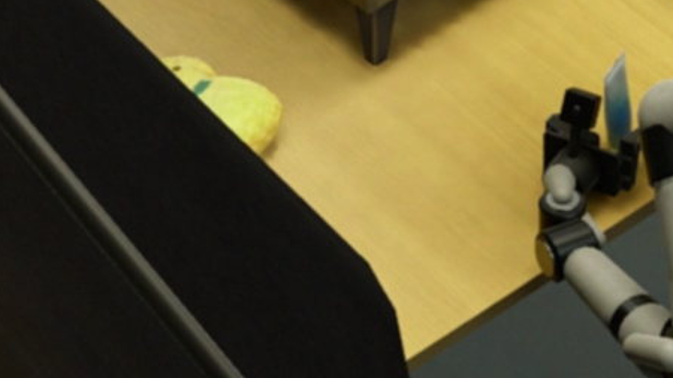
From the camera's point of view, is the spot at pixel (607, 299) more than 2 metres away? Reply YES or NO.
YES
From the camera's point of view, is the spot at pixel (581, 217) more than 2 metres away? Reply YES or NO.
YES
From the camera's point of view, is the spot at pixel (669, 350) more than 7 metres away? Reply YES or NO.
NO
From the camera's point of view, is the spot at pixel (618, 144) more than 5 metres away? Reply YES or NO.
NO
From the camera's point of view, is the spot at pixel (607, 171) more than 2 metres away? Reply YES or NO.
YES
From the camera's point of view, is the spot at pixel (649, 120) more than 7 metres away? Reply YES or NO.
NO
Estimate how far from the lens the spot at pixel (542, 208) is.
3.70 metres, roughly.
